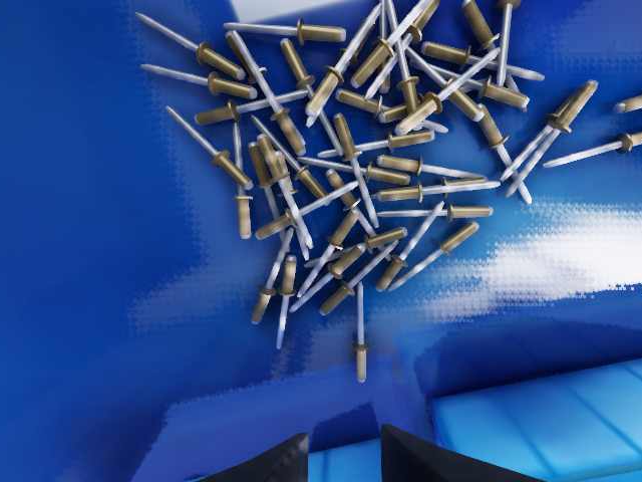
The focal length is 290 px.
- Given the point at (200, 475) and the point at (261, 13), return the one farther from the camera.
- The point at (200, 475).
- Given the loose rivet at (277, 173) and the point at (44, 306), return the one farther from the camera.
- The point at (44, 306).
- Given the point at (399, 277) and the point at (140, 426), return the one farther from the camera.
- The point at (140, 426).
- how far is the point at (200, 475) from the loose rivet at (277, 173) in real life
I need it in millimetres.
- About 146 mm.
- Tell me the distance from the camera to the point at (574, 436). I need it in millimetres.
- About 89 mm.
